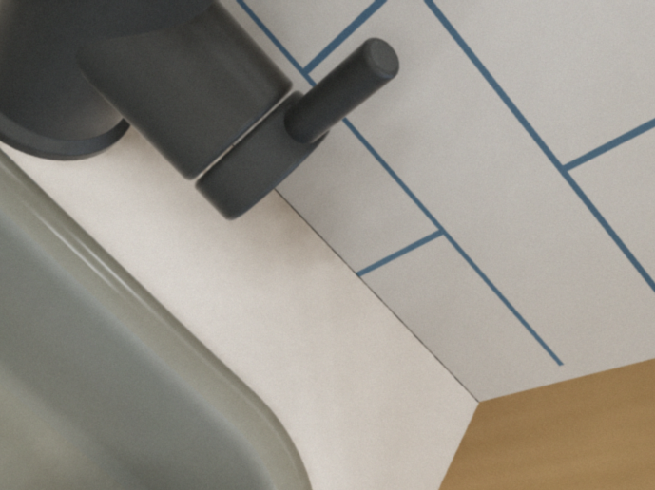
width across the tap @ (251,157):
1 centimeter
the tap @ (251,157) z-depth:
13 centimeters
